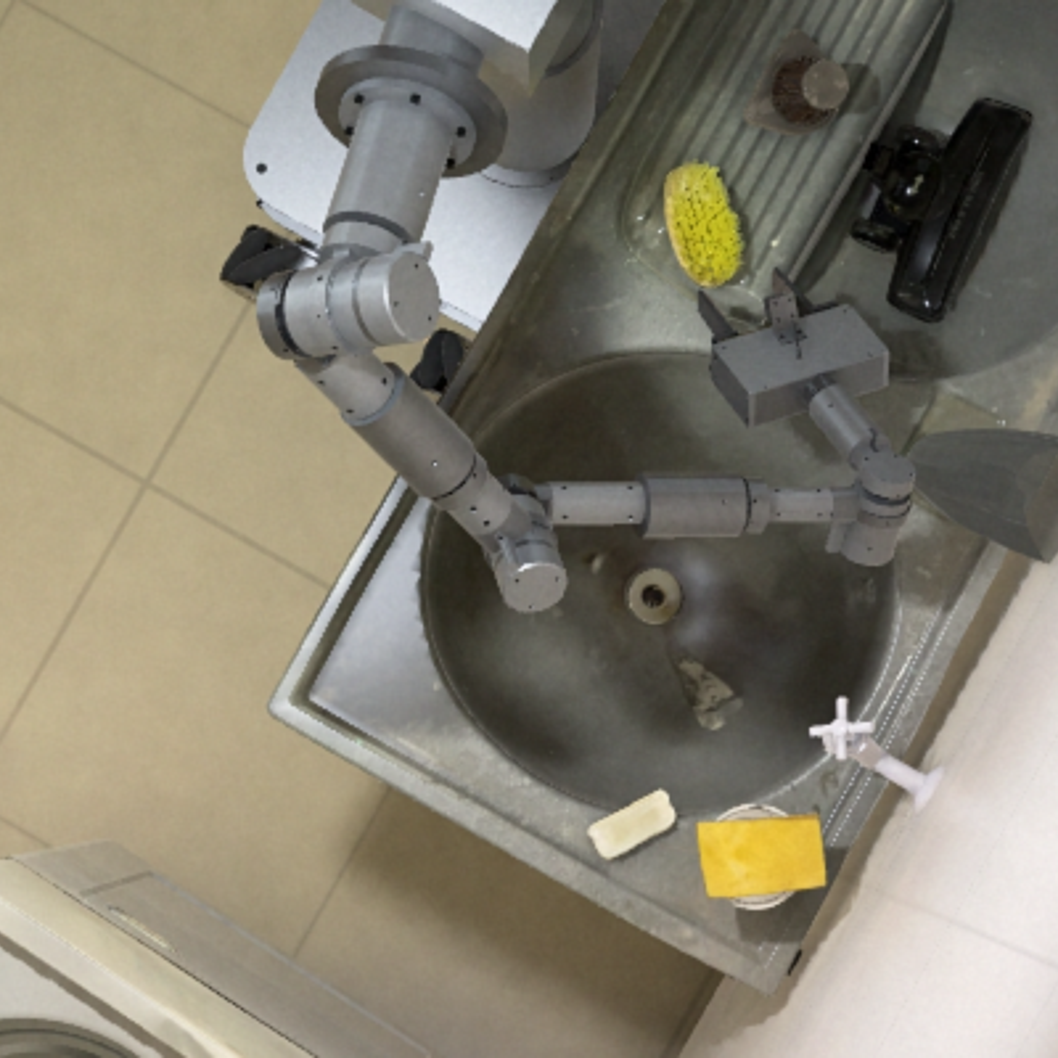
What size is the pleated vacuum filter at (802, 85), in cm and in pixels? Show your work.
True size ≈ 9.5 cm
Opposite edges: (777, 132), (822, 51)
Size in pixels = √((822 - 777)² + (132 - 51)²) = 93 px
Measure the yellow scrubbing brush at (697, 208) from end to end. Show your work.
True size ≈ 12.6 cm
Opposite edges: (683, 164), (722, 282)
Size in pixels = √((722 - 683)² + (282 - 164)²) = 124 px
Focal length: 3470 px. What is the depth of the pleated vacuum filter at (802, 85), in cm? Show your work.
Distance = focal length · true size / size in pixels = 3470 · 9.5 / 93 = 354.5 cm
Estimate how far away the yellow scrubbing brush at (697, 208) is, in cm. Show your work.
Distance = focal length · true size / size in pixels = 3470 · 12.6 / 124 = 352.6 cm
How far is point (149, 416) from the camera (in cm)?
431.1
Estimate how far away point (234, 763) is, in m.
4.277
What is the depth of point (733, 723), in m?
3.597
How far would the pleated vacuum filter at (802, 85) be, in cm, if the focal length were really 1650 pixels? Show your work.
Distance = focal length · true size / size in pixels = 1650 · 9.5 / 93 = 168.5 cm
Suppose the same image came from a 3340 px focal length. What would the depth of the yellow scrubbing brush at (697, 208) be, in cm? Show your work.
Distance = focal length · true size / size in pixels = 3340 · 12.6 / 124 = 339.4 cm
